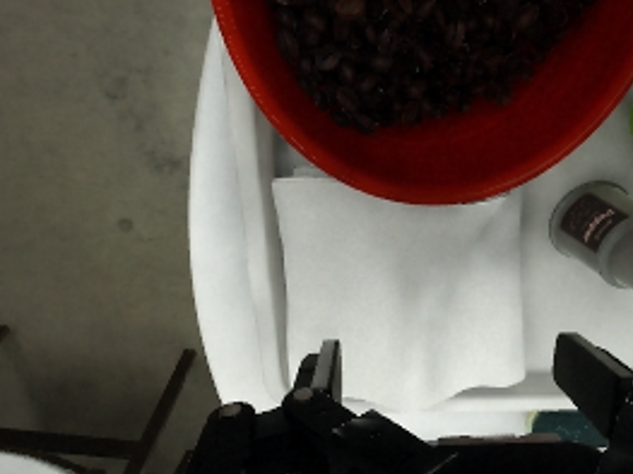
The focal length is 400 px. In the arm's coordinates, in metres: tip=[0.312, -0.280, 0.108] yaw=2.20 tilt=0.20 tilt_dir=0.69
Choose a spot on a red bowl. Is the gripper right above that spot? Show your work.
Red bowl: pixel (533, 123)
Spot straight below the gripper: (423, 290)
Gap right in the image ~ 0.044 m
Gap up in the image ~ 0.083 m
Image right, in the arm's axes = (cos(yaw), sin(yaw)) = (cos(2.20), sin(2.20)) = (-0.589, 0.808)
Image up, in the arm's axes = (-sin(yaw), cos(yaw)) = (-0.808, -0.589)
Move = gap right * image right + gap up * image up = 0.044 * (-0.589, 0.808) + 0.083 * (-0.808, -0.589) = (-0.093, -0.013) m
Goal = tip + move = (0.312, -0.280) + (-0.093, -0.013) = (0.219, -0.293) m
Distance to move = sqrt((-0.093)**2 + (-0.013)**2) = 0.094 m
Lined up (within 0.02 m)? 0.094 >= 0.02, so no
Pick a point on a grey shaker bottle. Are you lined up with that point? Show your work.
Grey shaker bottle: pixel (617, 229)
Spot straight below the gripper: (423, 290)
Gap right in the image ~ 0.088 m
Gap up in the image ~ 0.036 m
Image right, in the arm's axes = (cos(yaw), sin(yaw)) = (cos(2.20), sin(2.20)) = (-0.589, 0.808)
Image up, in the arm's axes = (-sin(yaw), cos(yaw)) = (-0.808, -0.589)
Move = gap right * image right + gap up * image up = 0.088 * (-0.589, 0.808) + 0.036 * (-0.808, -0.589) = (-0.081, 0.050) m
Goal = tip + move = (0.312, -0.280) + (-0.081, 0.050) = (0.231, -0.230) m
Distance to move = sqrt((-0.081)**2 + 0.050**2) = 0.095 m
Lined up (within 0.02 m)? 0.095 >= 0.02, so no
